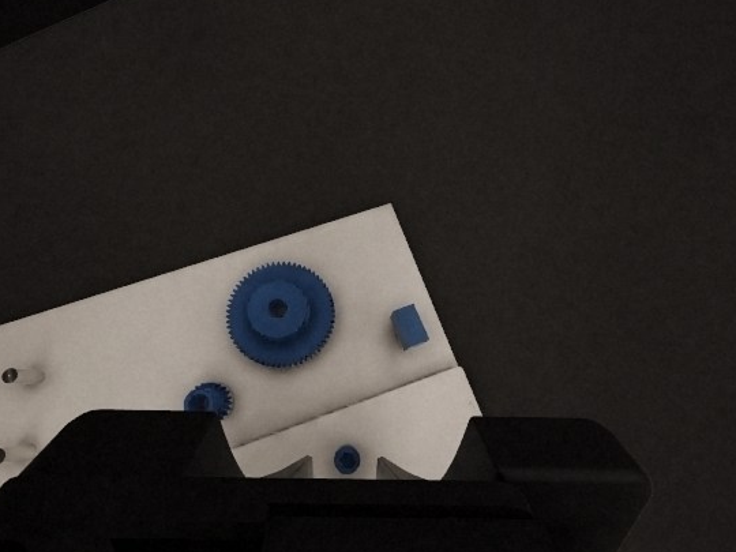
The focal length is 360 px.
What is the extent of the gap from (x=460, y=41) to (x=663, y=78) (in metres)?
0.156

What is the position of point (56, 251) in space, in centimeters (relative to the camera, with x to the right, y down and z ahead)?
(-19.9, -1.4, 22.6)

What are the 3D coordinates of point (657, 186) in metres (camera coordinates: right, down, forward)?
(0.201, -0.060, 0.267)

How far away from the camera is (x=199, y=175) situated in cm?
24.9

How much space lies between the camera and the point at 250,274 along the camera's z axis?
21.2 cm

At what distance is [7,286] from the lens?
217mm

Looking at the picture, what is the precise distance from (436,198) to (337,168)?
71 millimetres

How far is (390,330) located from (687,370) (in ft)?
0.610

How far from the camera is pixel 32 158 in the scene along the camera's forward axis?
0.808ft

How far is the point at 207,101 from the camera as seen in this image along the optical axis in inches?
10.57

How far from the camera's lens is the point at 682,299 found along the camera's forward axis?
0.240m

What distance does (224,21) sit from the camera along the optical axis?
0.292m

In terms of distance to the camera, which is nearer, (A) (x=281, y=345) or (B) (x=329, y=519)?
(B) (x=329, y=519)

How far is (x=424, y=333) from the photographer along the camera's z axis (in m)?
0.190

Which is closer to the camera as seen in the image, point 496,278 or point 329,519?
point 329,519

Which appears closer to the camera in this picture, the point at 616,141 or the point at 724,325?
the point at 724,325

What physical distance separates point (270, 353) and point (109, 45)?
26.5 cm

